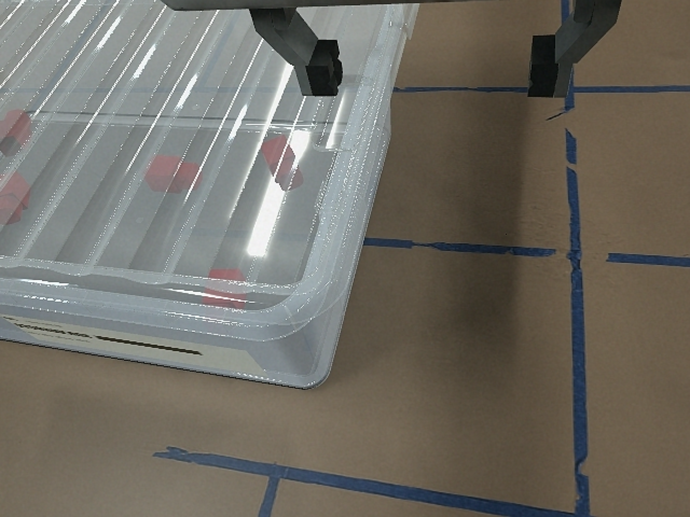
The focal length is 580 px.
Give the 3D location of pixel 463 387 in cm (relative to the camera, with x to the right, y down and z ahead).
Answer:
(10.2, 11.1, 49.8)

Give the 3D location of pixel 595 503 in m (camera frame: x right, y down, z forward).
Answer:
(0.187, 0.183, 0.431)

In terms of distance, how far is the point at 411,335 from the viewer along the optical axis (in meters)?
0.534

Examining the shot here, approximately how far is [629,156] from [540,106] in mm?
119

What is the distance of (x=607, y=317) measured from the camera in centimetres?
51.3

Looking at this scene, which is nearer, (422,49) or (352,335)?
(352,335)

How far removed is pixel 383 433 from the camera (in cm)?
48.6

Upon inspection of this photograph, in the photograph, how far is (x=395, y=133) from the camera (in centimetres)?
68.9

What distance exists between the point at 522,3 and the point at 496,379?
55.3cm

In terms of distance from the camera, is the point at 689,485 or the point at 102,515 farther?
the point at 102,515

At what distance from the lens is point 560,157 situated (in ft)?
2.055

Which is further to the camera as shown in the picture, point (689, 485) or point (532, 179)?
point (532, 179)

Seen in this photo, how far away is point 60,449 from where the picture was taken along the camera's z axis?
524 millimetres

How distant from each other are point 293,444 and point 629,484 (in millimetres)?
264

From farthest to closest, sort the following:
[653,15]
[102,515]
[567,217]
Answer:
[653,15]
[567,217]
[102,515]

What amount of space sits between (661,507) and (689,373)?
0.375 ft

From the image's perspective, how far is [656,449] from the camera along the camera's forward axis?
445mm

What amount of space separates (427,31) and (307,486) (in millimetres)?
607

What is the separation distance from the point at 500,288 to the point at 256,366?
23.9cm

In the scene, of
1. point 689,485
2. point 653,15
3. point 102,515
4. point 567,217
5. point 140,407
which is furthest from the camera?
point 653,15

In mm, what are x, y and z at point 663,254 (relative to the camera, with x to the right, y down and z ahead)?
(297, -4, 540)

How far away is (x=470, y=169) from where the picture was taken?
0.637 metres

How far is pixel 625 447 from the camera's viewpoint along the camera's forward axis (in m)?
0.450
